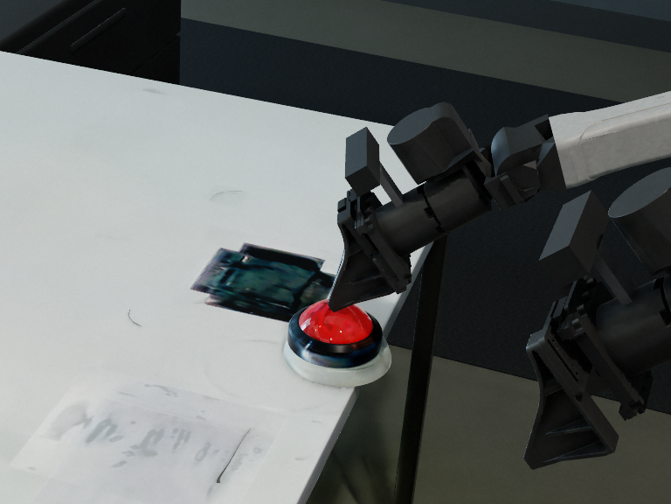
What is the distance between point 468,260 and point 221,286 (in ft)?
5.344

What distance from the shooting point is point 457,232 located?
10.782ft

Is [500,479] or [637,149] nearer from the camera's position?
[637,149]

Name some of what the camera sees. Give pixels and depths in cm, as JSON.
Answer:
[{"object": "red button", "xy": [358, 360], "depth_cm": 145.3}]

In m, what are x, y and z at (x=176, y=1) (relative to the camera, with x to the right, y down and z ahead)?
(-0.348, -0.550, 3.003)

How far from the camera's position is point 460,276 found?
10.206 feet

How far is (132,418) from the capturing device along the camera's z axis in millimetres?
1379

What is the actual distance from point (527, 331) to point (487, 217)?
499 mm

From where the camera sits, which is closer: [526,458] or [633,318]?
[633,318]

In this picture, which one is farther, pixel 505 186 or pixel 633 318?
pixel 505 186

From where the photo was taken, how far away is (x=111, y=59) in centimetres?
274.7

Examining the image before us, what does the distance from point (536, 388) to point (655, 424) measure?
241 mm

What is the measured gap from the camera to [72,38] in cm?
256.2

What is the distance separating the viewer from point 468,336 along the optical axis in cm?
289.9

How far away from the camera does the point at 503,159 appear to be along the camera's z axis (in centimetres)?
133.5

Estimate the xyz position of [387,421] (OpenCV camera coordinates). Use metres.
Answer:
(0.100, 0.324, 2.633)

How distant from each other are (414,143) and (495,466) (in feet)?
4.352

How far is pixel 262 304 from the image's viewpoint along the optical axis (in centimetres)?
158.0
